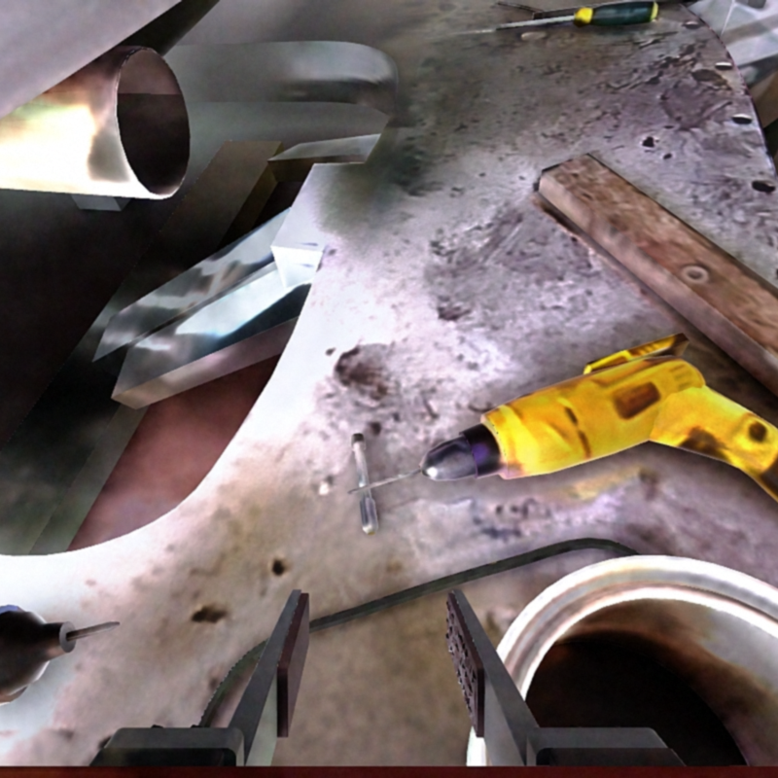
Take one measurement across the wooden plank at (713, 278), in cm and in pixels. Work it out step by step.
True size ~ 7.4 cm
Edge pixels: (685, 317), (731, 254)
Size in the image = sqrt((731 - 685)**2 + (317 - 254)**2) = 78 px
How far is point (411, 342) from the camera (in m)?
0.53
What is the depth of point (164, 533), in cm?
43.7
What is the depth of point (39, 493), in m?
1.01
